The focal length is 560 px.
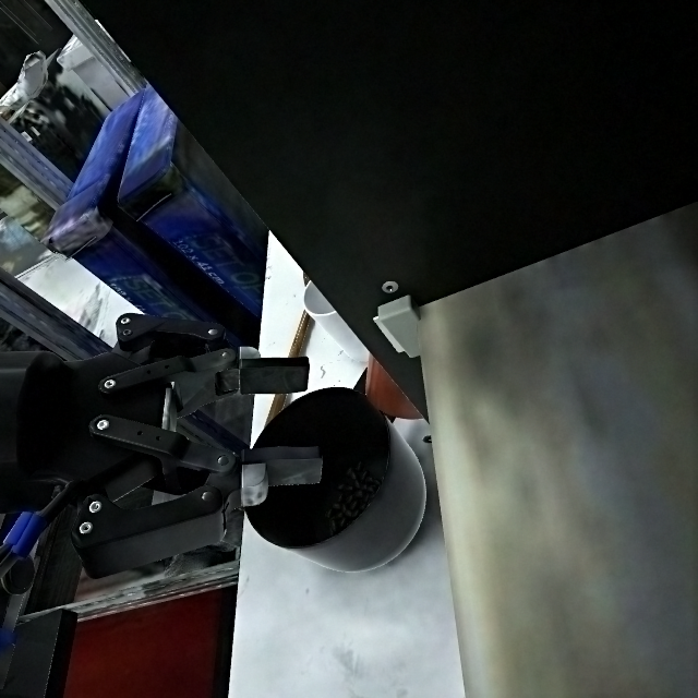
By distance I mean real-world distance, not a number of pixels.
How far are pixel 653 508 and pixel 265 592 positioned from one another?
40.3 centimetres

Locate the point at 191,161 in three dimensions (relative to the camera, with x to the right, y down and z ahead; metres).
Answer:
(-0.219, -0.260, 0.780)

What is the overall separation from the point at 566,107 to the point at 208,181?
71.6 cm

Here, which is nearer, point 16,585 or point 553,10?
point 553,10

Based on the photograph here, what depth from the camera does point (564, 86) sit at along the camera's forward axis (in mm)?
147

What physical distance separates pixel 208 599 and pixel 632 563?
64.84 inches

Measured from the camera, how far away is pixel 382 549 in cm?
40.3

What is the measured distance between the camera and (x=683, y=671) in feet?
0.376

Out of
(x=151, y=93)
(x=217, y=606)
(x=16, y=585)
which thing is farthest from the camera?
(x=217, y=606)

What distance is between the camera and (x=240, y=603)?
0.477m

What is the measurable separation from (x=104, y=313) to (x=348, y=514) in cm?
92.8

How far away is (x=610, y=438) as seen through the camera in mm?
148

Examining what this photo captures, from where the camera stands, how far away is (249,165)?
0.160 meters

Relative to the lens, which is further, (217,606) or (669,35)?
(217,606)

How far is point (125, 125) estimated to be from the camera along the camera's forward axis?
0.907 m

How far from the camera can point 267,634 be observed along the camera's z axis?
1.473ft

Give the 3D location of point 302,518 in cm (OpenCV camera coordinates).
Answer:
(-4.0, 14.5, 47.9)

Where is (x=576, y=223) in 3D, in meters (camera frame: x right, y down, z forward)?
(0.074, -0.041, 0.181)

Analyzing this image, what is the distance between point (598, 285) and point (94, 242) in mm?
766

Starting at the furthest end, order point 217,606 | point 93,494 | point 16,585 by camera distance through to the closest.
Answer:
1. point 217,606
2. point 16,585
3. point 93,494

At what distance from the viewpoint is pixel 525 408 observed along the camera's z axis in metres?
0.165

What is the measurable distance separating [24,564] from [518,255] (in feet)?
0.930
